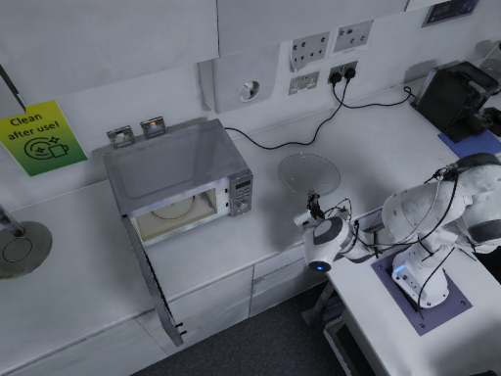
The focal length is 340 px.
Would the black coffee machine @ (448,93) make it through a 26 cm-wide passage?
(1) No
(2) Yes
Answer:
1
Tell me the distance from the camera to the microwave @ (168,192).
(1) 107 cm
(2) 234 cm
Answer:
1
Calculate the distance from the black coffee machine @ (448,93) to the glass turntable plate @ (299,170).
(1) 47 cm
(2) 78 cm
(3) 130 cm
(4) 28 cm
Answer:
2
